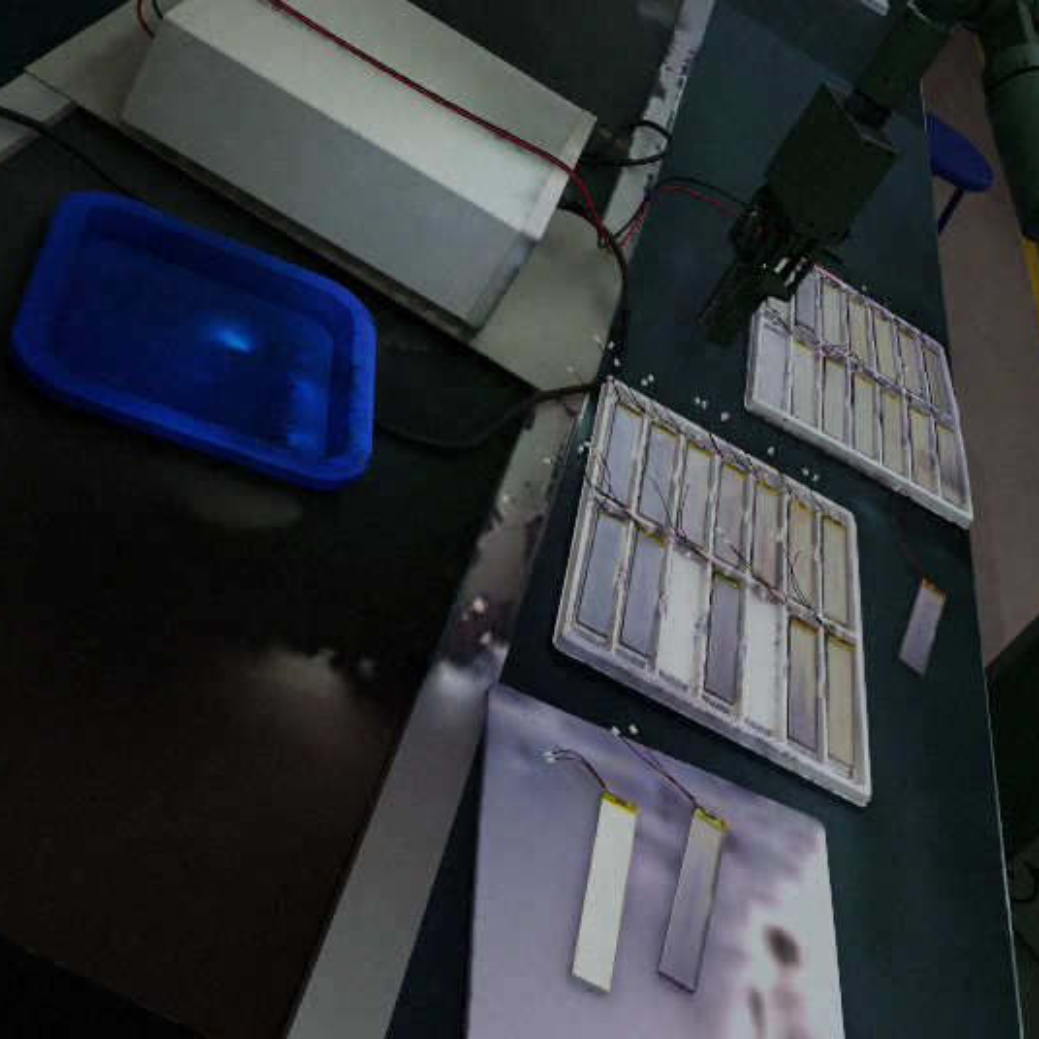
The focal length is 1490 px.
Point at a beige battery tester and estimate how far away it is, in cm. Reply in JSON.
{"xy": [404, 179], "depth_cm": 112.2}
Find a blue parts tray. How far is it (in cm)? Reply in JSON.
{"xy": [152, 307], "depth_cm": 102.4}
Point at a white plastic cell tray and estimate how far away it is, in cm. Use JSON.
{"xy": [768, 330], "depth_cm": 145.2}
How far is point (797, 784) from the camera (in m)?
0.99
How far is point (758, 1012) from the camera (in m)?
0.82
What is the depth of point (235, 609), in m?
0.86
